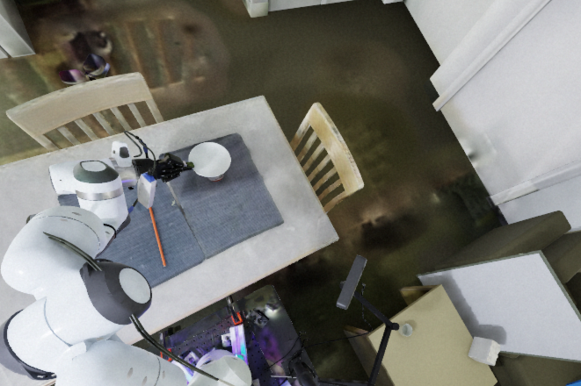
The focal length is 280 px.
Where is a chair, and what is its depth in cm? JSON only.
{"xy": [76, 102], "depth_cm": 95.9}
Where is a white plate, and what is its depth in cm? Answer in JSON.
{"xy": [214, 156], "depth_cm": 98.5}
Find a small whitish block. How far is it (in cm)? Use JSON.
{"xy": [480, 345], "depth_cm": 150.9}
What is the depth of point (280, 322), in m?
1.067
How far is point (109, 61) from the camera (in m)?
1.859
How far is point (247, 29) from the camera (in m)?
2.203
